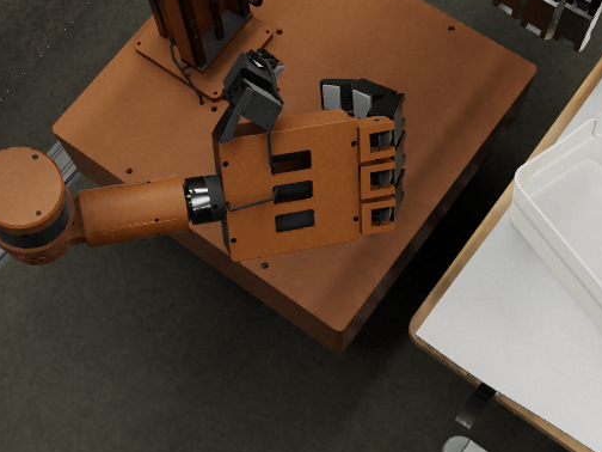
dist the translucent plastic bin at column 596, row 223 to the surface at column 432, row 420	0.67 meters
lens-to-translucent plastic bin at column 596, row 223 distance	1.00 meters
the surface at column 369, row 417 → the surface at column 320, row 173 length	0.91 meters
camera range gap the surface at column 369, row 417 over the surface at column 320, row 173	0.81 meters
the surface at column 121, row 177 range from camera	1.42 meters
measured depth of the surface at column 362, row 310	1.36 meters
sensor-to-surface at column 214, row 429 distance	1.56 meters
